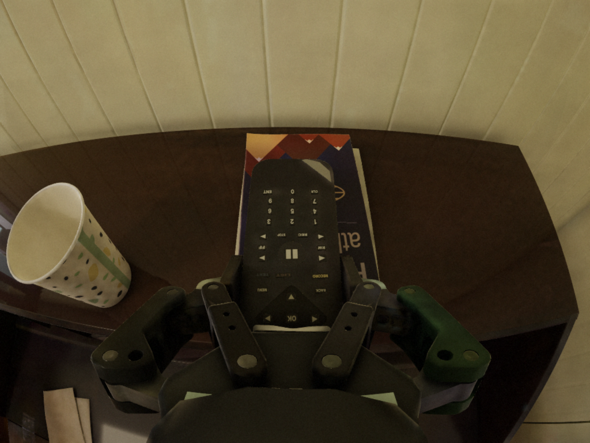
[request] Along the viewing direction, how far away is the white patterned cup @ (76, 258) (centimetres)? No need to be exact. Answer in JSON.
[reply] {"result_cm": 18}
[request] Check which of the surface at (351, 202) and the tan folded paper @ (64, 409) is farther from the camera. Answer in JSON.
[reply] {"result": "tan folded paper @ (64, 409)"}
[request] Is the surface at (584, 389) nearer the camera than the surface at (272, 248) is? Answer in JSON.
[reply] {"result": false}
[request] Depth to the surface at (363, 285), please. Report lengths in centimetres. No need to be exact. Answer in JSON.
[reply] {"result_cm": 14}
